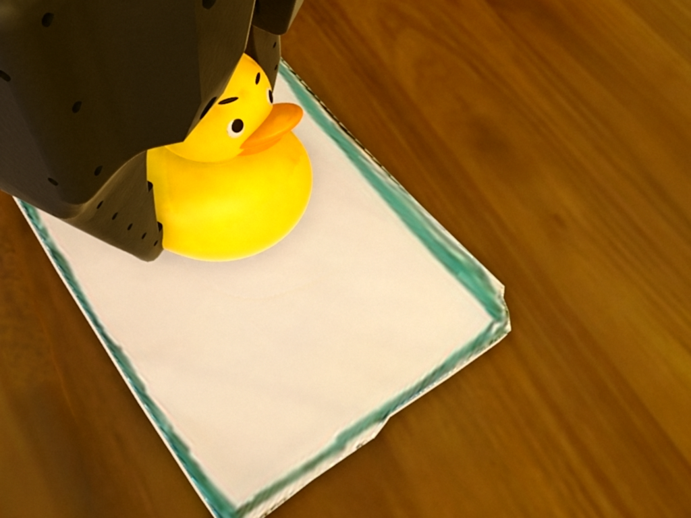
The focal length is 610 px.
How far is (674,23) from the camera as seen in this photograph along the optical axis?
10.43 inches

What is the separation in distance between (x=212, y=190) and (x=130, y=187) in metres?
0.031

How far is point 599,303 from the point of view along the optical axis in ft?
0.642

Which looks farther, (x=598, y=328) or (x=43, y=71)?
(x=598, y=328)

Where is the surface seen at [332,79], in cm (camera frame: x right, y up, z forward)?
(-0.5, 6.7, 22.7)

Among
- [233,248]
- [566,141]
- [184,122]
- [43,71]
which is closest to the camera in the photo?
[43,71]

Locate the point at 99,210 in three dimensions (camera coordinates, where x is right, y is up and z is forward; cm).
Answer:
(-4.1, 0.8, 10.0)

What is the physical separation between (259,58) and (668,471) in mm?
158

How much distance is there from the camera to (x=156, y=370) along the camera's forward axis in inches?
6.56

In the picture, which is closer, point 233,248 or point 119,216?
point 119,216

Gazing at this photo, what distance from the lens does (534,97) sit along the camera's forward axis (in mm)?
235

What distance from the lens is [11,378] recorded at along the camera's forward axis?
164 millimetres

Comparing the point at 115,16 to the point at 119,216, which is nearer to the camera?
the point at 115,16

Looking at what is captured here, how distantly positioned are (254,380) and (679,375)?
0.425 ft

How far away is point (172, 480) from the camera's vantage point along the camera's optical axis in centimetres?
15.7

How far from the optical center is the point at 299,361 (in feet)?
0.566

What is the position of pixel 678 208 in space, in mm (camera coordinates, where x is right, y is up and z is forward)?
(119, 18, 218)

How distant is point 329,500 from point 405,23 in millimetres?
183

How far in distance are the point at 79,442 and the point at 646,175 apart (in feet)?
0.678

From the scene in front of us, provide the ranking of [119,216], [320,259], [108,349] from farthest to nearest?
[320,259], [108,349], [119,216]

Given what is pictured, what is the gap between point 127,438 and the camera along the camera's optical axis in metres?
0.160

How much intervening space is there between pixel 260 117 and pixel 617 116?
164 mm

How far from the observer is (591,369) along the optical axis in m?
0.185
